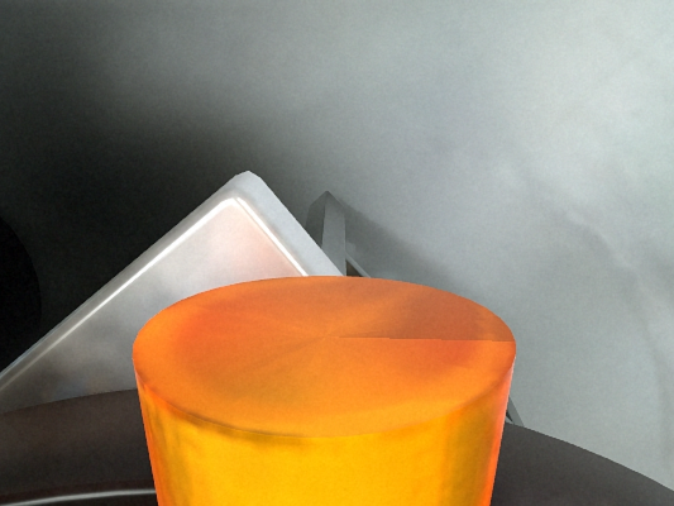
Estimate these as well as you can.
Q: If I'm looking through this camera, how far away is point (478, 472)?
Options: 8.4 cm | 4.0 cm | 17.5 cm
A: 8.4 cm
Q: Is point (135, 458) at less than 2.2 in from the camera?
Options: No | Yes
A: No
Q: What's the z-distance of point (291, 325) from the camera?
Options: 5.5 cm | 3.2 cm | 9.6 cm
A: 9.6 cm
